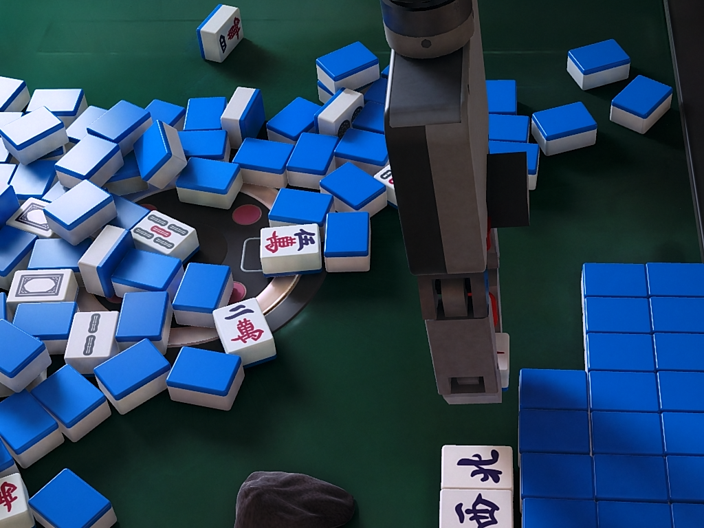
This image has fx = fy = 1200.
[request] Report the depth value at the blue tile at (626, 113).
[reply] Around 40 inches.
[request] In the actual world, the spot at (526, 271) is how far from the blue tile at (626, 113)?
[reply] Roughly 8 inches.
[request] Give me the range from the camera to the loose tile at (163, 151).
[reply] It's roughly 38 inches from the lens.
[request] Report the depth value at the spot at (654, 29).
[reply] Estimated at 44 inches.
